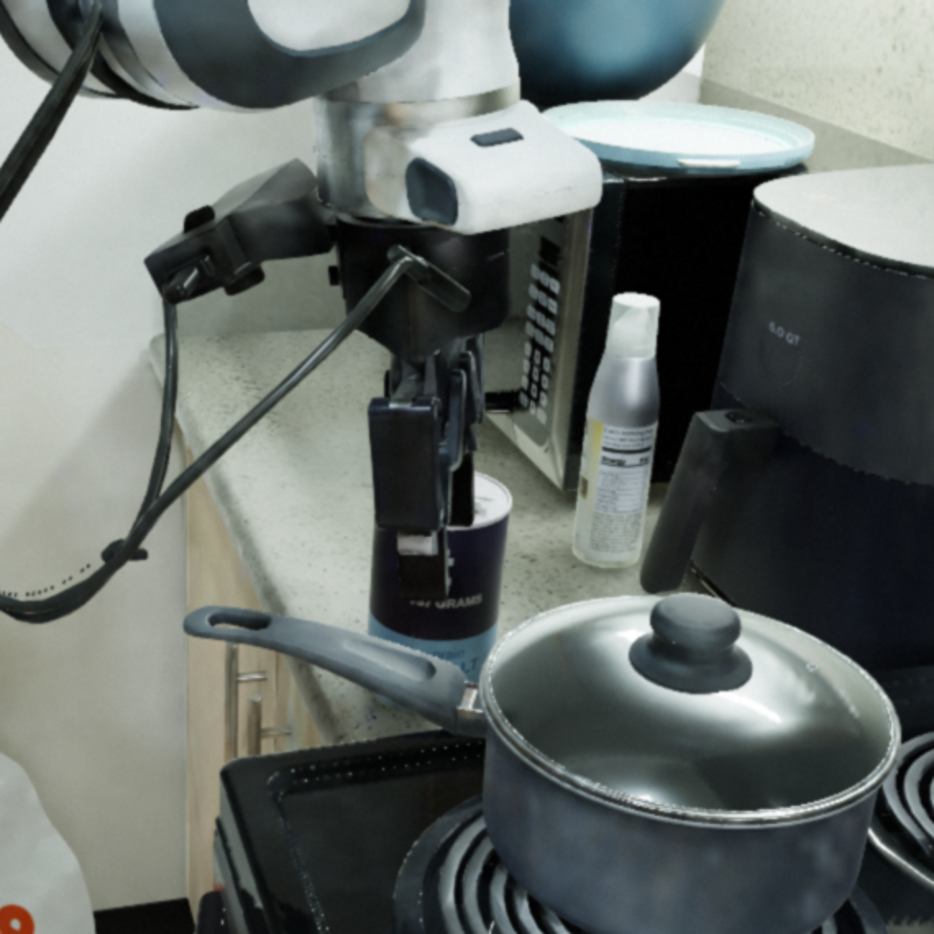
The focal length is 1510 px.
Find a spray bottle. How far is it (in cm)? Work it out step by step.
Pixel: (614, 457)
Endpoints: (583, 456), (651, 464)
Size in pixels = √((651 − 583)² + (464 − 456)²) = 68 px
Physical size ≈ 5.1 cm
Distance from the camera = focal length × physical size ÷ size in pixels = 1510 × 5.1 ÷ 68 = 113.2 cm
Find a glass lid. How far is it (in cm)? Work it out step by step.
Pixel: (736, 729)
Endpoints: (496, 644), (887, 775)
Size in pixels = √((887 − 496)² + (775 − 644)²) = 412 px
Physical size ≈ 18.8 cm
Distance from the camera = focal length × physical size ÷ size in pixels = 1510 × 18.8 ÷ 412 = 68.9 cm
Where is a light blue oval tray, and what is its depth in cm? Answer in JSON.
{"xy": [680, 145], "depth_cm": 124.3}
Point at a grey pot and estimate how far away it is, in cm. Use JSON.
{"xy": [581, 852], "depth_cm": 67.1}
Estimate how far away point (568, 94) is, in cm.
136.0
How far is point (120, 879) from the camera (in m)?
1.914
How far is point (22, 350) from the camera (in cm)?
160.0
